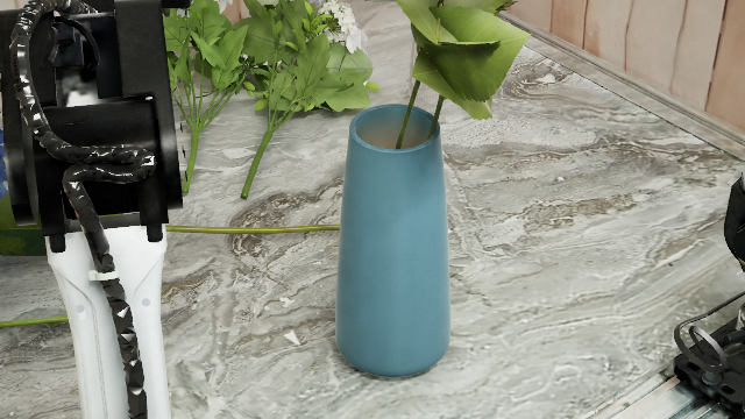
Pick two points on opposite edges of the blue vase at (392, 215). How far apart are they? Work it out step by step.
True span ≈ 22.4 cm
Edges: (392, 103), (392, 378)
Span in the image = 378 - 103 = 275 px
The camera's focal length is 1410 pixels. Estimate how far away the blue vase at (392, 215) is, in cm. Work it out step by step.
Distance = focal length × true span / span in the image = 1410 × 22.4 / 275 = 114.9 cm
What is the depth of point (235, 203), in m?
1.355
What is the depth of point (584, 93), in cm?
151.8
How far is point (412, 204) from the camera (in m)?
1.057
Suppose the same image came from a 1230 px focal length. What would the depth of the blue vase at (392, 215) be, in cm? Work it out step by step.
Distance = focal length × true span / span in the image = 1230 × 22.4 / 275 = 100.2 cm
